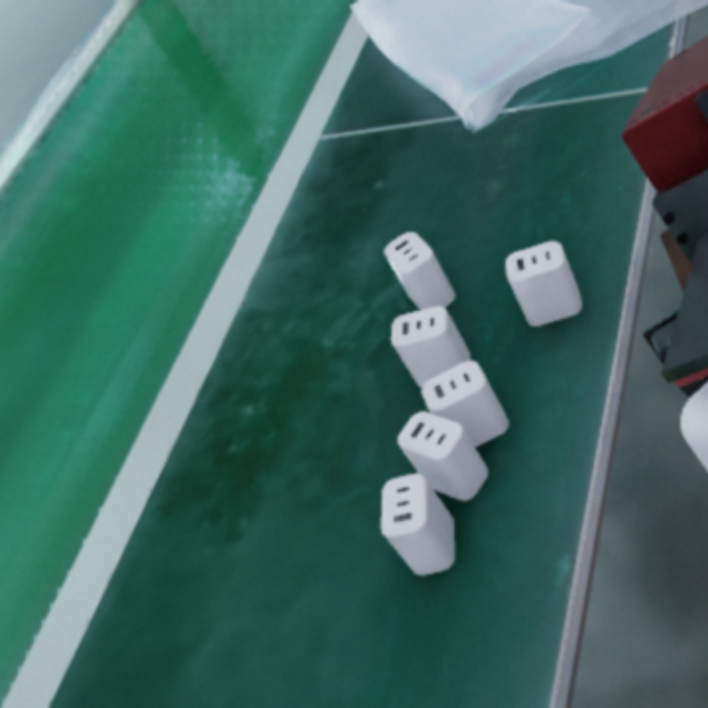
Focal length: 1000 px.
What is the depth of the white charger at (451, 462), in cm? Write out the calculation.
True size ≈ 6.6 cm
Edge pixels: (411, 417), (477, 491)
Size in the image = sqrt((477 - 411)^2 + (491 - 417)^2) = 99 px
Distance from the camera = focal length * true size / size in the image = 1000 * 6.6 / 99 = 66.7 cm
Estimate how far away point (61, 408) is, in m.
0.879
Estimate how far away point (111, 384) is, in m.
0.877
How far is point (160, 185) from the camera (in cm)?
106.4
